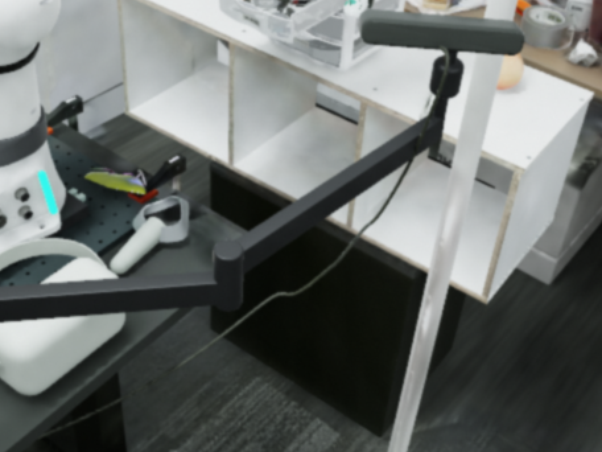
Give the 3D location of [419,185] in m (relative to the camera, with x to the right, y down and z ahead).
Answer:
(0.247, -0.084, 1.808)

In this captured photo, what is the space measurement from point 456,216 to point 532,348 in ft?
3.836

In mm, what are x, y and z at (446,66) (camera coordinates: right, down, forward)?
(149, -163, 880)

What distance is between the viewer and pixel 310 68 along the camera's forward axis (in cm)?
156.4

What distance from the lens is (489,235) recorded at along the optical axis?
1.703 metres

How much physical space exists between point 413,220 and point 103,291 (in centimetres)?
100.7

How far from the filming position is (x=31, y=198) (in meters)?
1.137

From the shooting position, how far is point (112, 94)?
2870 mm

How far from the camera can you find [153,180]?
127.8 centimetres

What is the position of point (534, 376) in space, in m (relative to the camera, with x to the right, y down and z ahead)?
(0.575, 0.368, 2.152)

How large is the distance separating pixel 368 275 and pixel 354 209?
0.474 ft

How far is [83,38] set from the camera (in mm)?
2669

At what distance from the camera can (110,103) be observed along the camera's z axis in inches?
112.42

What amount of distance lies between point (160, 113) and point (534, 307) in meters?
1.112

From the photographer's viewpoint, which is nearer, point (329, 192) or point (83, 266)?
point (329, 192)

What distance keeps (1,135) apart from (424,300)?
0.626 m

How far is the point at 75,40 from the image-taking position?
2647mm

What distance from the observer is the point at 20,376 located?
3.225ft

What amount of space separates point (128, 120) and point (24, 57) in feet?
6.087
